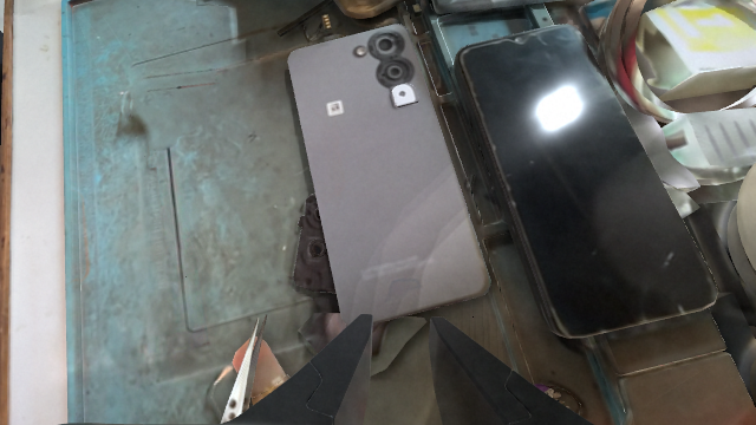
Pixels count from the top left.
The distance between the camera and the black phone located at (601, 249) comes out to 138 mm.
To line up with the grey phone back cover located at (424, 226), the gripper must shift right.
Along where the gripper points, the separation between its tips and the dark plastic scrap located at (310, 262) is 56 mm.
